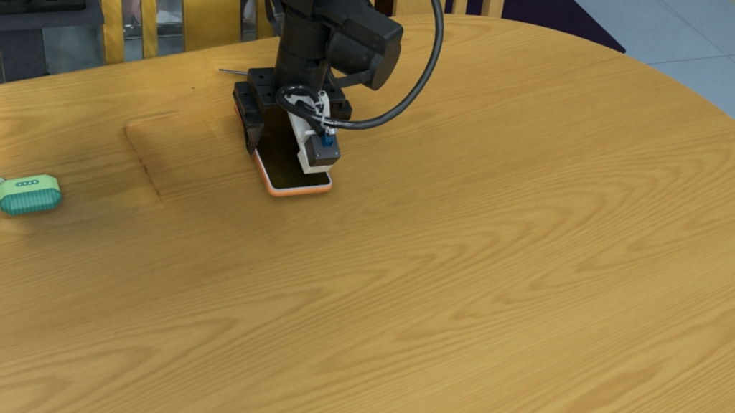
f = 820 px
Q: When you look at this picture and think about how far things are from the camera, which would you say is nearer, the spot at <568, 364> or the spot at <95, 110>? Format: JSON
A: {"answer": "spot at <568, 364>"}
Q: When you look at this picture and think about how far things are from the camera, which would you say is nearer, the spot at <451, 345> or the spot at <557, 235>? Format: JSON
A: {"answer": "spot at <451, 345>"}
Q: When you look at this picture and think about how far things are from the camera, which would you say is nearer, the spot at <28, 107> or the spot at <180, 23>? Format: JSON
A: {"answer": "spot at <28, 107>"}
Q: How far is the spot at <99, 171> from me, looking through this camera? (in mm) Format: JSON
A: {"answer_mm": 948}
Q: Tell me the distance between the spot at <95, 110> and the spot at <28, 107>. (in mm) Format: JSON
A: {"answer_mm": 78}
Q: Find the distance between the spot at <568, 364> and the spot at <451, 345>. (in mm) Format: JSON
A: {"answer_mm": 126}
